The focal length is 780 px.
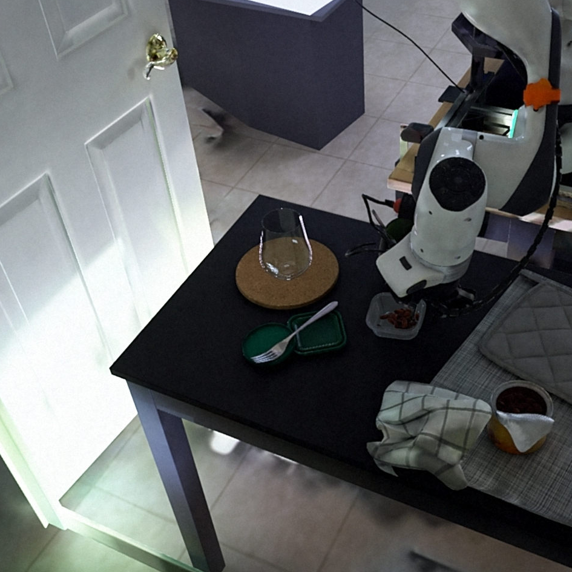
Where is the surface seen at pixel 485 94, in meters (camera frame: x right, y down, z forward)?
(0.437, -0.419, 1.706)

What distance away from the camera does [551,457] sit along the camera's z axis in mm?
1069

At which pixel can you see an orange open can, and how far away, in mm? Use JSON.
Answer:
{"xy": [522, 431], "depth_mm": 1029}

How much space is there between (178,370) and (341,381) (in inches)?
10.33

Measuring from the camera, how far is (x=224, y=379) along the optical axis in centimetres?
123.2

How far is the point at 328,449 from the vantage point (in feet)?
3.665

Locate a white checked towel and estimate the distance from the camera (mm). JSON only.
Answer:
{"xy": [431, 432], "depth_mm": 1044}

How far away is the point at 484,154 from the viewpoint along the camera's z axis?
3.298 feet

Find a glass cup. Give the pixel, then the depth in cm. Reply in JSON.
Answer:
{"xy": [282, 229], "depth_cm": 137.4}

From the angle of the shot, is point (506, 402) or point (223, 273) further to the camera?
point (223, 273)

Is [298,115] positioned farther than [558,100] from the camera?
Yes

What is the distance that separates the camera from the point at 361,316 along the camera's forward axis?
4.284ft

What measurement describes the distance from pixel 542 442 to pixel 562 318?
25.1 centimetres

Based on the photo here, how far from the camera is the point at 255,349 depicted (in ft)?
4.153

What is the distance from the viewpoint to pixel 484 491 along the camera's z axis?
103.1 centimetres

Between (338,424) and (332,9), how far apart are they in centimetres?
189.5

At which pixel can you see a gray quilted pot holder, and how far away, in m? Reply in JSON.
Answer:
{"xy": [528, 343], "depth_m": 1.210}

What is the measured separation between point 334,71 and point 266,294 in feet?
5.696

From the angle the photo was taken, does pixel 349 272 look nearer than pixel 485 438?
No

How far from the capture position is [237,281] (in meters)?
1.380

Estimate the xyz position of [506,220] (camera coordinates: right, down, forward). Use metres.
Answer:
(0.441, -0.131, 1.547)
